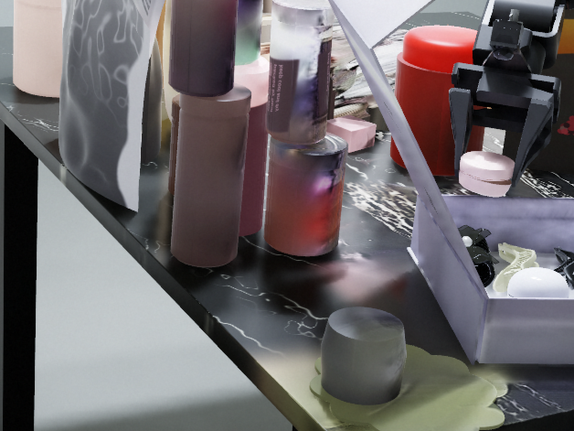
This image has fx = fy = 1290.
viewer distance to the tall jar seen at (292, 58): 114.7 centimeters.
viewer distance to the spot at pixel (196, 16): 107.2 centimeters.
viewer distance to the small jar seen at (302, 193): 117.5 centimeters.
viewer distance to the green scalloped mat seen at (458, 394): 97.5 centimeters.
